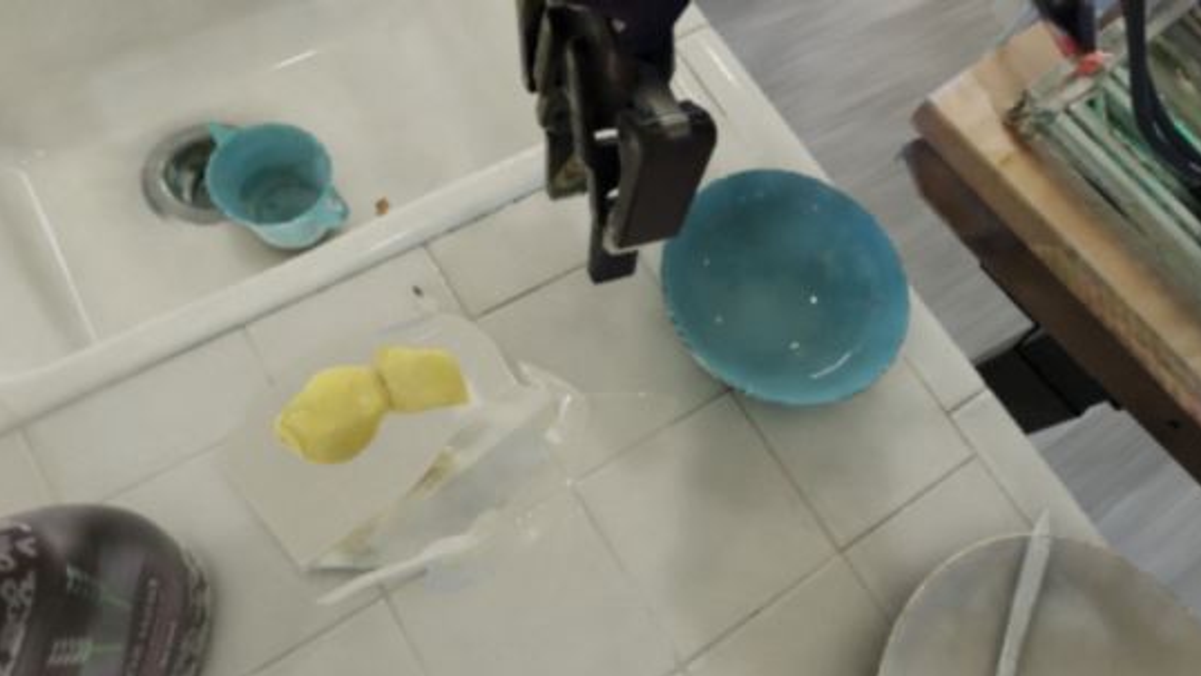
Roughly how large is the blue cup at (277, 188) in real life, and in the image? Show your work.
True size ≈ 10.1 cm
Edges: (277, 123), (277, 247)
Size in the image = 247 - 123 = 124 px
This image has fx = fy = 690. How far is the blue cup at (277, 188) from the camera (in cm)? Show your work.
Distance from the camera = focal length × true size / size in the image = 690 × 10.1 / 124 = 56.2 cm
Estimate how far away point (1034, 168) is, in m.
0.657
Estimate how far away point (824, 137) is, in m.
1.646
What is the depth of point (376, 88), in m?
0.668
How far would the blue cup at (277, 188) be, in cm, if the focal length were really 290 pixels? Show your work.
Distance from the camera = focal length × true size / size in the image = 290 × 10.1 / 124 = 23.6 cm
